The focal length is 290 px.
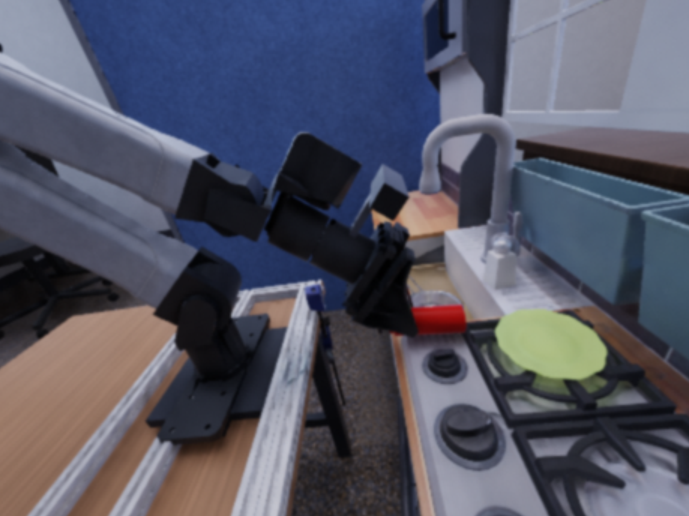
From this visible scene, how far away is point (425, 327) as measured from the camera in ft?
1.12

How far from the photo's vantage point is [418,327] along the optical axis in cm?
34.3

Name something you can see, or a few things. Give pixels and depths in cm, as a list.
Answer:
- yellow-green plate [542, 353]: 29.1 cm
- microwave door [451, 11]: 56.5 cm
- tap spout [430, 176]: 48.3 cm
- stove knob [472, 440]: 23.5 cm
- red ketchup bottle [431, 315]: 34.3 cm

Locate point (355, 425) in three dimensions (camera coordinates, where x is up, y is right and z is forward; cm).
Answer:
(-50.0, 3.3, 84.1)

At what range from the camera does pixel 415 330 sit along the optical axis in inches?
13.44

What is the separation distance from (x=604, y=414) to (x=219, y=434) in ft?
1.17

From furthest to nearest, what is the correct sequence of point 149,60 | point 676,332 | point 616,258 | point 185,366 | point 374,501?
point 149,60 > point 374,501 > point 185,366 > point 616,258 > point 676,332

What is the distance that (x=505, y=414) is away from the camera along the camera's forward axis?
10.02 inches

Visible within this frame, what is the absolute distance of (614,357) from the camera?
285 millimetres

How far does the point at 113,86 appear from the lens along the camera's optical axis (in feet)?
3.13

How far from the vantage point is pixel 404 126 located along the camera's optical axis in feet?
3.19

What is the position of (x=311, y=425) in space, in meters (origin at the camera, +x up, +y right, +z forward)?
(-0.425, -0.082, 0.717)

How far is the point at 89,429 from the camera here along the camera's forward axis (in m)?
0.35

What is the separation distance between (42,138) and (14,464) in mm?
366

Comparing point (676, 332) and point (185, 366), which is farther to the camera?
point (185, 366)

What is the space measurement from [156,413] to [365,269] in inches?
11.71

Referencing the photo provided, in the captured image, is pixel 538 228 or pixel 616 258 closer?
pixel 616 258

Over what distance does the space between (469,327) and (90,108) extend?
1.431 ft
